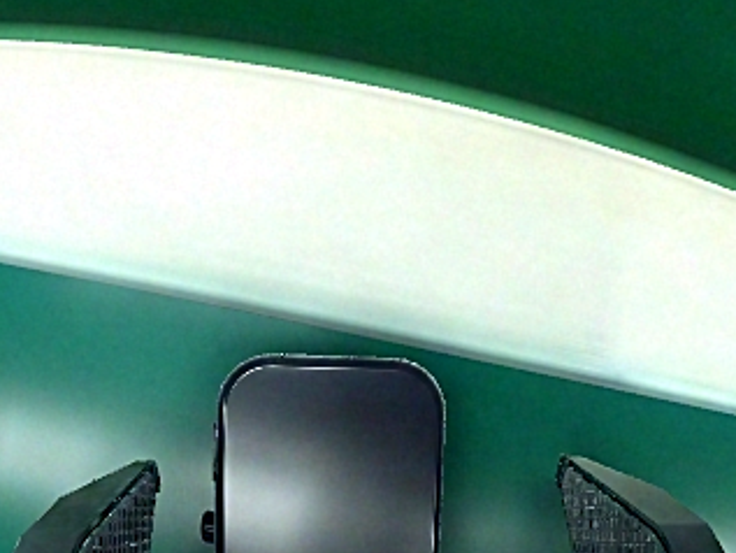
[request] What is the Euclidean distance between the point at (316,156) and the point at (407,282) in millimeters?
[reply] 30
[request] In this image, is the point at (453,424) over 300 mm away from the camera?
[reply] nope
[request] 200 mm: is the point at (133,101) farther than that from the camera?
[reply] nope
